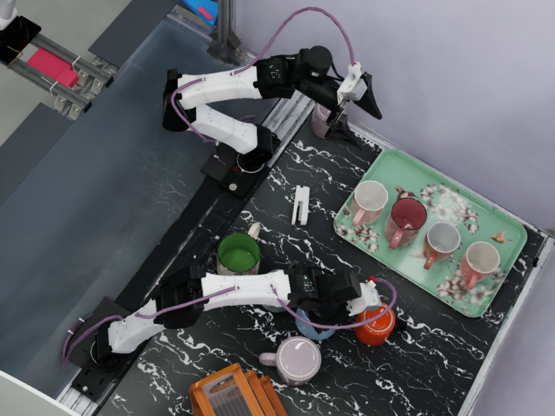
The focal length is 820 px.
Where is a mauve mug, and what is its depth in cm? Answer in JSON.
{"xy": [296, 358], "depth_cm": 186.0}
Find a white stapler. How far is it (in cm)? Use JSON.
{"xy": [304, 194], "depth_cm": 209.6}
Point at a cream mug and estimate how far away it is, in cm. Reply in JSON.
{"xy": [244, 254], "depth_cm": 203.3}
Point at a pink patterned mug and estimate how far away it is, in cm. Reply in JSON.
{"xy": [400, 235], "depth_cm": 196.6}
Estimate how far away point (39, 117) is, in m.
2.170
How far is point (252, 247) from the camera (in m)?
1.996
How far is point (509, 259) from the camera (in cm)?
207.9
